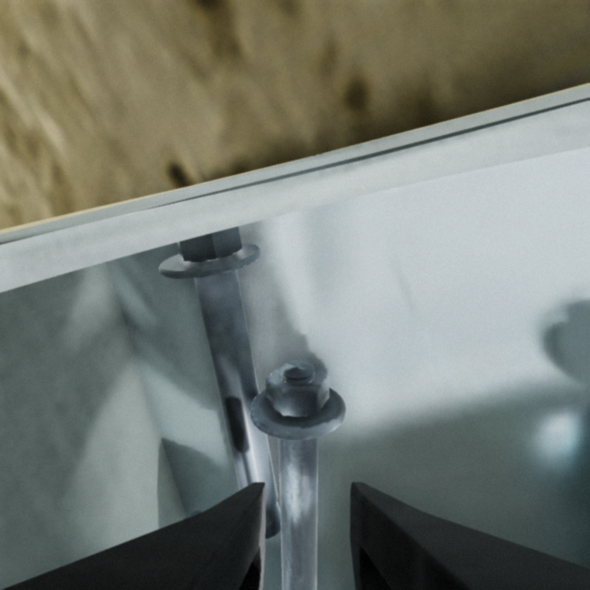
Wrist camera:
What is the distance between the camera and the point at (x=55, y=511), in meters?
It's roughly 0.093 m from the lens.
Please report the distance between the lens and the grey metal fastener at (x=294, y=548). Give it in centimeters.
12.1 cm.
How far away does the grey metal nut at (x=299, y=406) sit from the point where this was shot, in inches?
The camera is 4.1 in from the grey metal nut at (x=299, y=406).
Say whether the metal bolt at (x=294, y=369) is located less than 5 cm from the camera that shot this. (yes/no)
no
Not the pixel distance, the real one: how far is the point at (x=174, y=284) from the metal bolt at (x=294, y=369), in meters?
That's roughly 0.038 m.
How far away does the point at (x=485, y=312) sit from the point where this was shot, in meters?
Around 0.105 m.
